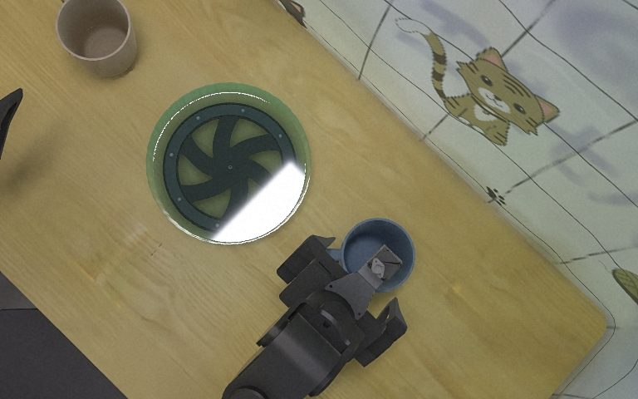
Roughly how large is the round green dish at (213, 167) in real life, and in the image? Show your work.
Real size: about 21.1 cm
Opposite edges: (146, 163), (311, 163)
Apparent size = 311 - 146 = 165 px
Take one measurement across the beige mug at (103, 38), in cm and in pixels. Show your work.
Real size: about 9.1 cm
Opposite edges: (58, 38), (135, 38)
Apparent size = 135 - 58 = 77 px
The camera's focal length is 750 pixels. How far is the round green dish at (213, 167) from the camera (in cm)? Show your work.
Distance = focal length * real size / apparent size = 750 * 21.1 / 165 = 95.9 cm
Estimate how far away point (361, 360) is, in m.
0.80
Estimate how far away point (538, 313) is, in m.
0.99
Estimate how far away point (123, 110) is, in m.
0.98
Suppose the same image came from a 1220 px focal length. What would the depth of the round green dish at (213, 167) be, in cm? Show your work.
Distance = focal length * real size / apparent size = 1220 * 21.1 / 165 = 156.0 cm
